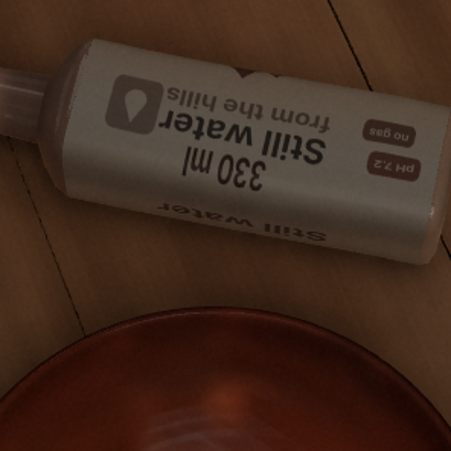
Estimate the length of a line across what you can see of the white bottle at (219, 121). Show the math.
Real span: about 6.6 cm
Endpoints: (200, 223), (230, 65)
Span in pixels = sqrt((230 - 200)^2 + (223 - 65)^2) = 161 px
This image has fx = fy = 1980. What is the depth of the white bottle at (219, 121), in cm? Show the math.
Depth = focal length * real span / span in pixels = 1980 * 6.6 / 161 = 81.2 cm
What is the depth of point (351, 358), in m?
0.749
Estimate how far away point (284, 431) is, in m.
0.769
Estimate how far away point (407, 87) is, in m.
0.861
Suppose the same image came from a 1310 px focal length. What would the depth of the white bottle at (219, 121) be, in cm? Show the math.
Depth = focal length * real span / span in pixels = 1310 * 6.6 / 161 = 53.7 cm
